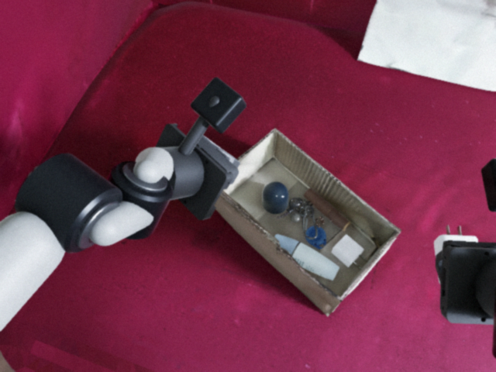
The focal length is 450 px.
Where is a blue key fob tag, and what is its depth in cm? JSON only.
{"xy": [316, 242], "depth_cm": 58.5}
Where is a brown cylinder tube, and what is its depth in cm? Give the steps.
Location: (322, 202)
Opposite edges: (306, 191), (334, 216)
Apparent size = √((334 − 306)² + (216 − 191)²) = 38 px
Physical size ≈ 5.1 cm
Depth = focal length × physical size ÷ apparent size = 450 × 5.1 ÷ 38 = 60.4 cm
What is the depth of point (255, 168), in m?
0.631
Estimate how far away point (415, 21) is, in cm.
67.5
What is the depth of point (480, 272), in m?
0.378
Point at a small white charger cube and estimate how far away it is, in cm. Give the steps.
Location: (342, 253)
Opposite edges: (343, 263), (359, 244)
Apparent size = √((359 − 343)² + (263 − 244)²) = 25 px
Physical size ≈ 3.0 cm
Depth = focal length × physical size ÷ apparent size = 450 × 3.0 ÷ 25 = 54.0 cm
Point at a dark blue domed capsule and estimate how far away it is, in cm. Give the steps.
Location: (280, 195)
Opposite edges: (261, 197), (289, 197)
Apparent size = 289 − 261 = 28 px
Physical size ≈ 3.6 cm
Depth = focal length × physical size ÷ apparent size = 450 × 3.6 ÷ 28 = 57.9 cm
